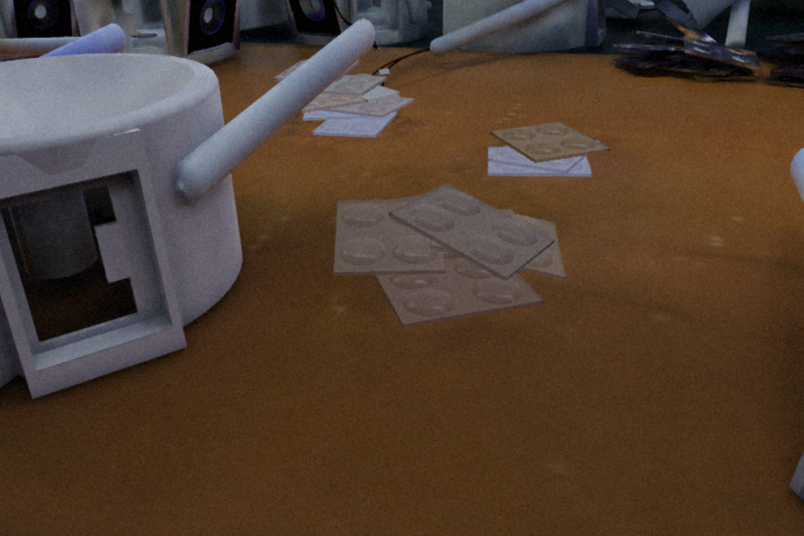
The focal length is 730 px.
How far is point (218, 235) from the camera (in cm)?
18.2
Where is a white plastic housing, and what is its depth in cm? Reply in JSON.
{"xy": [177, 207], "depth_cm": 16.5}
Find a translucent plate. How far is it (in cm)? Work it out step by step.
Location: (501, 249)
Edge pixels: (413, 199), (530, 260)
Span in the image = sqrt((530 - 413)^2 + (260 - 199)^2) = 132 px
True span ≈ 3.5 cm
Depth = focal length * true span / span in the image = 730 * 3.5 / 132 = 19.4 cm
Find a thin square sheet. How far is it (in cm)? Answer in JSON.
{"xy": [527, 140], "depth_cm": 26.1}
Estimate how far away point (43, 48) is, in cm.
45.8
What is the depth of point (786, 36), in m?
0.380
